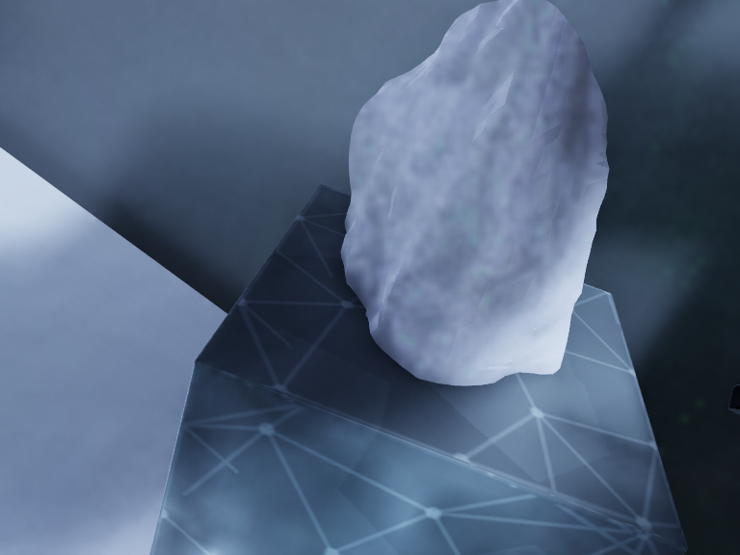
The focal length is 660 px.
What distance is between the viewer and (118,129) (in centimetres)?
38.3

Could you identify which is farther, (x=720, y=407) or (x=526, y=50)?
(x=720, y=407)

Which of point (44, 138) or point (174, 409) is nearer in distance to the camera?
point (174, 409)

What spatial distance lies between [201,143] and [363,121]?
194mm

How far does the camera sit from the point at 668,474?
0.26 m

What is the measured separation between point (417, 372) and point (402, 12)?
172 mm

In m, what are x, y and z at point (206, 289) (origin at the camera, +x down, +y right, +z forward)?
(0.007, -0.095, 0.381)

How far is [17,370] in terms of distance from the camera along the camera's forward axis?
27.9 centimetres

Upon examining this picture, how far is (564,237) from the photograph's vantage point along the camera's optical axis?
5.78 inches

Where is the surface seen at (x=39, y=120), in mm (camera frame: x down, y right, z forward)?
(-102, -214, 423)

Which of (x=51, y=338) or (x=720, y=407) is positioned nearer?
(x=720, y=407)

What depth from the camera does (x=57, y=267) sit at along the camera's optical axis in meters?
0.34

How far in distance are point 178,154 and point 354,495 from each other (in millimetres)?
266

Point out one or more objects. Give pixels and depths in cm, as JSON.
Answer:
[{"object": "tissue", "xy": [478, 198], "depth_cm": 14.0}]

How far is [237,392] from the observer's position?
5.43 inches

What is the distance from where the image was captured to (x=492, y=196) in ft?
0.45

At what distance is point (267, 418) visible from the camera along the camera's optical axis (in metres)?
0.14

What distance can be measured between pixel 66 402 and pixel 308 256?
0.15 m
